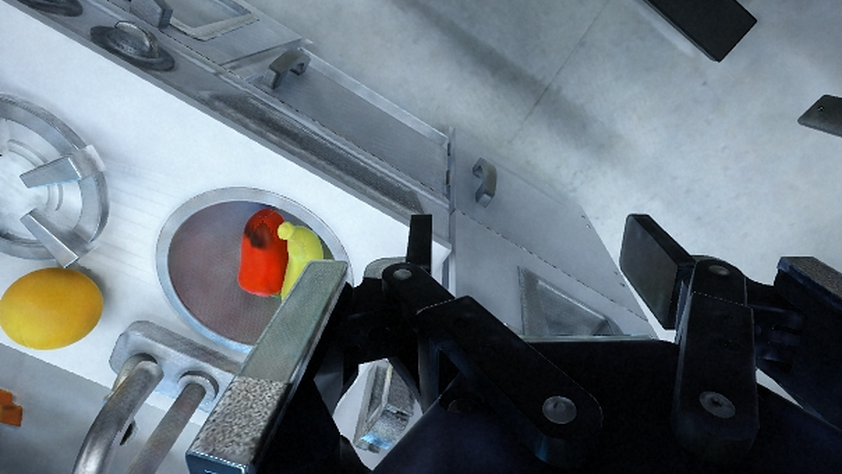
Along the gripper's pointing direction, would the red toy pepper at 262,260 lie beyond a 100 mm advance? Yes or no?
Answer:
Yes
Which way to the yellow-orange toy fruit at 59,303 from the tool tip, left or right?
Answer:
Left
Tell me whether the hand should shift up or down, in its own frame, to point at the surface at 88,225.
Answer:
Down
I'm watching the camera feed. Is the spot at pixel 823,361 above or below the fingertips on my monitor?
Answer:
Below
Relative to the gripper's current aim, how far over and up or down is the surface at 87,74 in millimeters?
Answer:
Left 271 mm, up 24 mm
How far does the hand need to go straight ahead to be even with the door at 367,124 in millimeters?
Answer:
385 mm
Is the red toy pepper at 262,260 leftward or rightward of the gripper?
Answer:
Left
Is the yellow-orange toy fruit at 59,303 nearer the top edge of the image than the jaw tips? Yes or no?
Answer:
No
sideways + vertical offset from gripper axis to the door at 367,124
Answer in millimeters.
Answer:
Left 106 mm, down 59 mm
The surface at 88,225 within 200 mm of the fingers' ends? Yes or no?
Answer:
No
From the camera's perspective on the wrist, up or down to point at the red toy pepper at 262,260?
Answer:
Down
